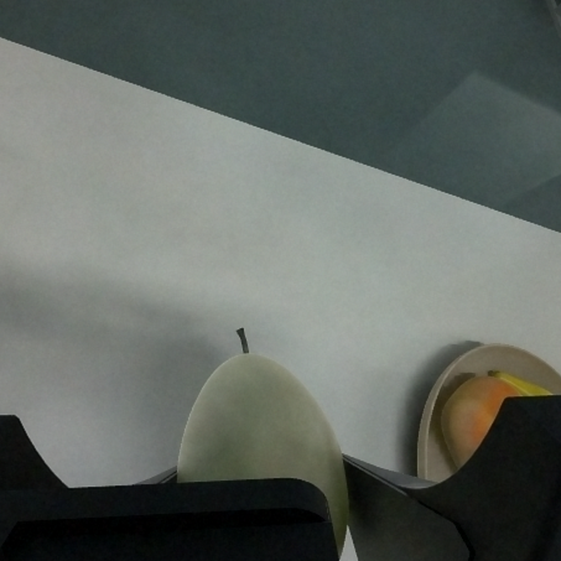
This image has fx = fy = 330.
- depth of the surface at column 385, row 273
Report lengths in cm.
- About 34.0 cm
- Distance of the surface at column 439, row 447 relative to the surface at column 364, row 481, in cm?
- About 23.4 cm
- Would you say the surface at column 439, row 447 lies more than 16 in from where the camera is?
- No
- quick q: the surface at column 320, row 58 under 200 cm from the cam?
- Yes
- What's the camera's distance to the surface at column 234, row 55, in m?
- About 1.352 m
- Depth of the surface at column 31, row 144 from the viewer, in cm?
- About 25.2 cm
